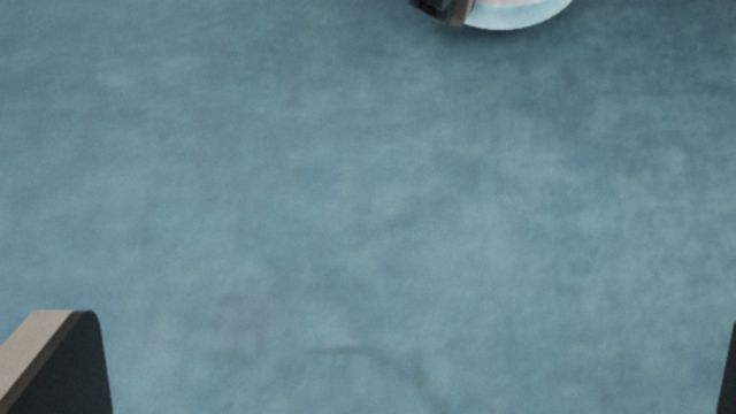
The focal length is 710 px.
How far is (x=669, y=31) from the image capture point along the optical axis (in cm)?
26.0

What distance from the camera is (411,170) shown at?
0.247m

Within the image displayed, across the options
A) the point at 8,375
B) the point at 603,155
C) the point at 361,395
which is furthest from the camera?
the point at 603,155

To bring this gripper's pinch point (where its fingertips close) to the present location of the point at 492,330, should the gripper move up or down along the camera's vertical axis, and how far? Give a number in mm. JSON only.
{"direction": "down", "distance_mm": 20}

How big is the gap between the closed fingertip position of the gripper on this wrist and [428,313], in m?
0.134

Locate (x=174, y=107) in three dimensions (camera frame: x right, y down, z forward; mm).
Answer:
(-69, -36, 254)

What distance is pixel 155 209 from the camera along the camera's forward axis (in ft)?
0.801

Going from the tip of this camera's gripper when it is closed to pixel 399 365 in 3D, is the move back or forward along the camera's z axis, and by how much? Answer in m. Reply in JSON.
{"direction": "forward", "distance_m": 0.128}

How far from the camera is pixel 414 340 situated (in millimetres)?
232

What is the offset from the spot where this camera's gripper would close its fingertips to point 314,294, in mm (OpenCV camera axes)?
(-24, 9, 134)

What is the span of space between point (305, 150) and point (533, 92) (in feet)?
0.276

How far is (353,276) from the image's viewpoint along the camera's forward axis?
0.238m

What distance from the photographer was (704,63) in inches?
10.12

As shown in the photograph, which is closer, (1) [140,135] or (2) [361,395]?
(2) [361,395]

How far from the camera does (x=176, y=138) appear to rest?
0.822 feet

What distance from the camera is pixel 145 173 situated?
9.74 inches

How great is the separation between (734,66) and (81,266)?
241mm

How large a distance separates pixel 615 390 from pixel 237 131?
154mm

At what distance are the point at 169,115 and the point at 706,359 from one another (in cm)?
20.0

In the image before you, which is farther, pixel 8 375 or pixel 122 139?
pixel 122 139

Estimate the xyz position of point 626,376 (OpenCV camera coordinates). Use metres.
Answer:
(0.083, 0.055, 0.229)

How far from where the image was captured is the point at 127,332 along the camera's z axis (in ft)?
0.766

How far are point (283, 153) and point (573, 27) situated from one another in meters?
0.116

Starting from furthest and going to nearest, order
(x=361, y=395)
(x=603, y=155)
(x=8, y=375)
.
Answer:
1. (x=603, y=155)
2. (x=361, y=395)
3. (x=8, y=375)

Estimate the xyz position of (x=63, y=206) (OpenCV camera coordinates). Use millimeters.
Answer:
(-105, 0, 244)
